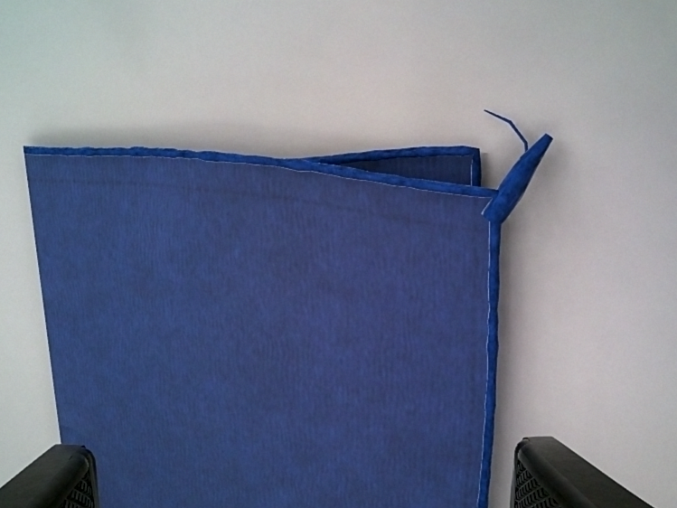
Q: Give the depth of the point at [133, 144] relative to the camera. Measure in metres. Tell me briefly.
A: The z-distance from the camera to the point at [133, 144] is 0.212 m.
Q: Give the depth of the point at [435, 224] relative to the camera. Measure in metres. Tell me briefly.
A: The z-distance from the camera to the point at [435, 224] is 0.174 m.
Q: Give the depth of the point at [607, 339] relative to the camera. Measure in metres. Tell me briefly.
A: The z-distance from the camera to the point at [607, 339] is 0.173 m.
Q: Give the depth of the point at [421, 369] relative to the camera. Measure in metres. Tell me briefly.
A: The z-distance from the camera to the point at [421, 369] is 0.185 m.
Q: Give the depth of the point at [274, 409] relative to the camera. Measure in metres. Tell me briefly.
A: The z-distance from the camera to the point at [274, 409] is 0.206 m.
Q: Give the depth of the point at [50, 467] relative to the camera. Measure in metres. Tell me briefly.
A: The z-distance from the camera to the point at [50, 467] is 0.106 m.
